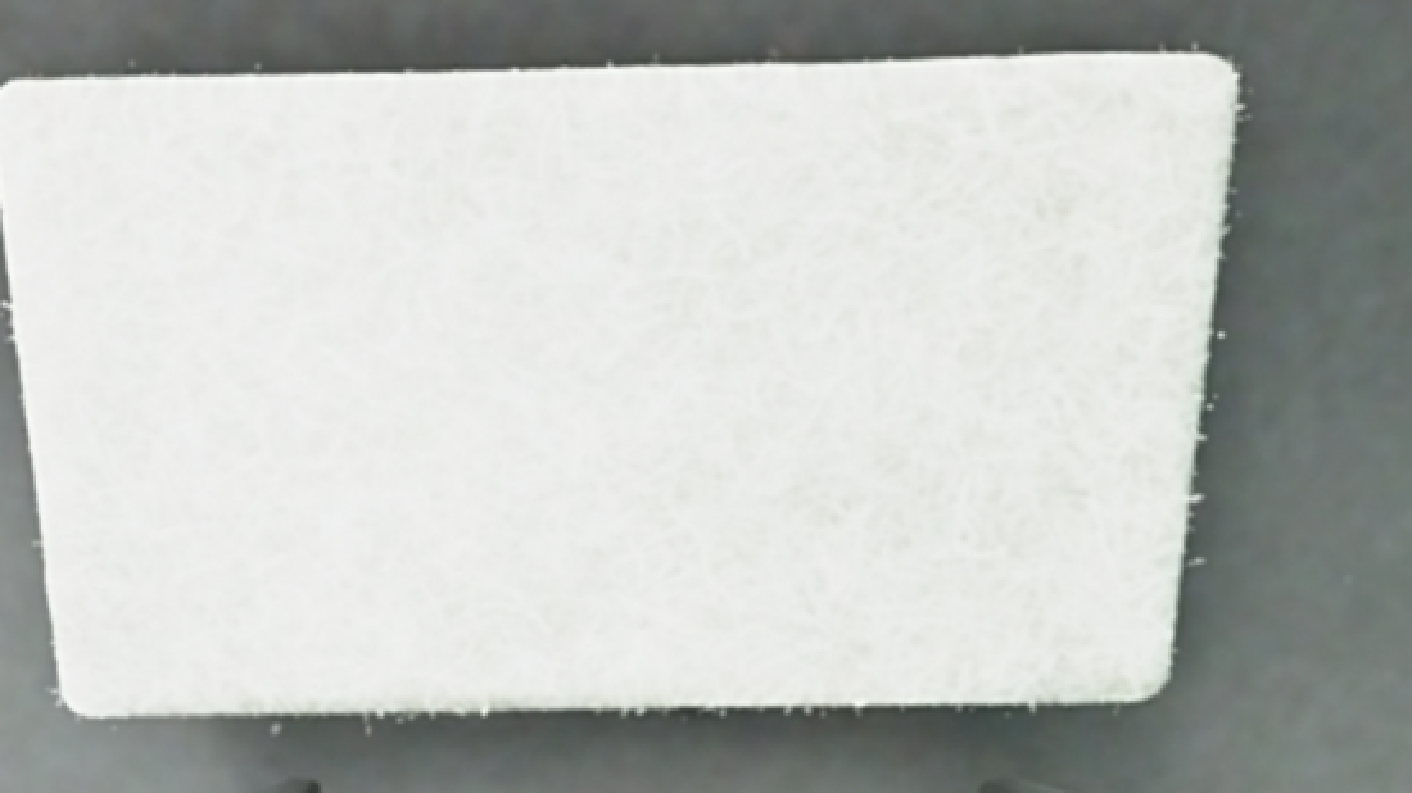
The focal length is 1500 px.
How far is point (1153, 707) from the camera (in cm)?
17.6
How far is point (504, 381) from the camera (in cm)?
13.2
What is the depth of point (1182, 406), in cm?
13.2
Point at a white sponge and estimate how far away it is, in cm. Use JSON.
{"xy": [514, 486], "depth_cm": 13.4}
